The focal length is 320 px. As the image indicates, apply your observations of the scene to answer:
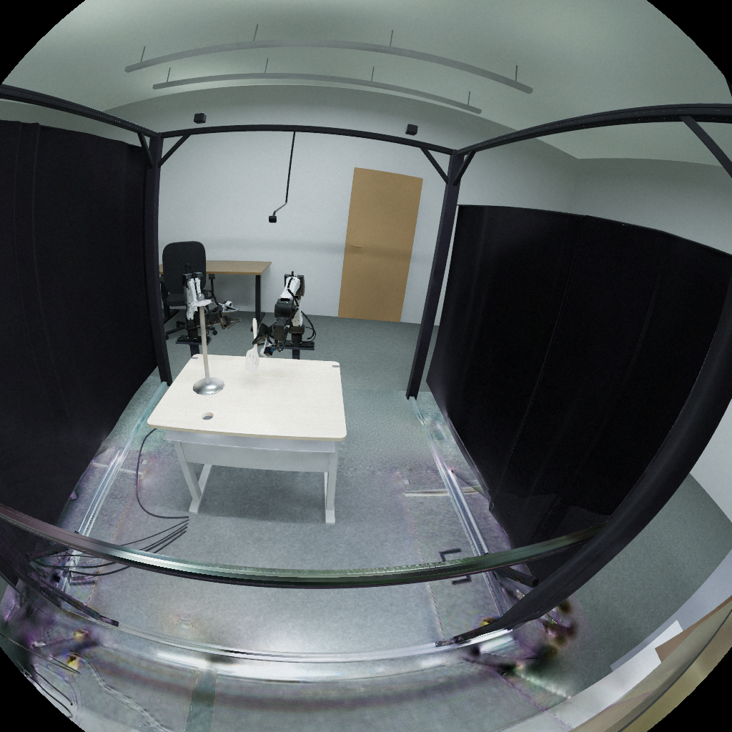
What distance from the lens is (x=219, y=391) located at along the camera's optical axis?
1.29 metres

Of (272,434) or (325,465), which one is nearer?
(272,434)

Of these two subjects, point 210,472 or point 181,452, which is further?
point 210,472

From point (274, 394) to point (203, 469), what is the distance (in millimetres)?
822

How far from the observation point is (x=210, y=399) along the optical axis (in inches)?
48.49

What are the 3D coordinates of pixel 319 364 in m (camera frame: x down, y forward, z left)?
(-0.009, 1.623, 0.241)

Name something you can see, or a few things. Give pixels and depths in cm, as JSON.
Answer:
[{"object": "utensil stand", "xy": [214, 388], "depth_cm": 128.6}]

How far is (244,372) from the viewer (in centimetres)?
145.5

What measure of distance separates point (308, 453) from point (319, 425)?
9.90 inches

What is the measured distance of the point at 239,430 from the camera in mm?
1096

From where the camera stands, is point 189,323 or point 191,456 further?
point 189,323

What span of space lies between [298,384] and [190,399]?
49.5cm

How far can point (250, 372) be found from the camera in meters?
1.46

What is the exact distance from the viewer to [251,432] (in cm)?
109.8

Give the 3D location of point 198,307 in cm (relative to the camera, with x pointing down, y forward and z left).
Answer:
(-27.1, 132.3, 78.0)

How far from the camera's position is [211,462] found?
134.2cm

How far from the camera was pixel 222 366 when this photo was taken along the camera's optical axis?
147.9 cm

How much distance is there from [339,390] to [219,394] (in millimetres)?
538
